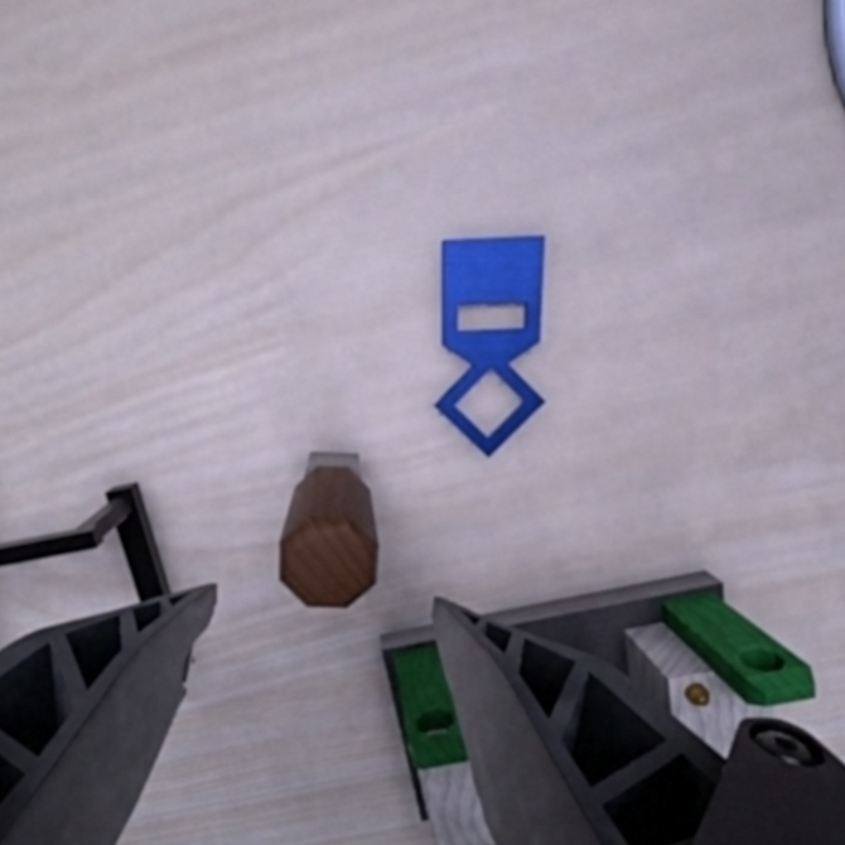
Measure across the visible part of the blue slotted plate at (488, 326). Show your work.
Actual size ≈ 7.5 cm
Opposite edges: (488, 237), (490, 456)
Size in pixels = sqrt((490 - 488)^2 + (456 - 237)^2) = 219 px
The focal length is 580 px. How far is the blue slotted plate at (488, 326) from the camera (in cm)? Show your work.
Distance = focal length * actual size / size in pixels = 580 * 7.5 / 219 = 19.9 cm
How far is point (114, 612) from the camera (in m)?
0.092
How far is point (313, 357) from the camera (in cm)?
20.5
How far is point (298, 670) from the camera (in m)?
0.237
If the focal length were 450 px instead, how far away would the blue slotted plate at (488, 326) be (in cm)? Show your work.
Distance = focal length * actual size / size in pixels = 450 * 7.5 / 219 = 15.4 cm
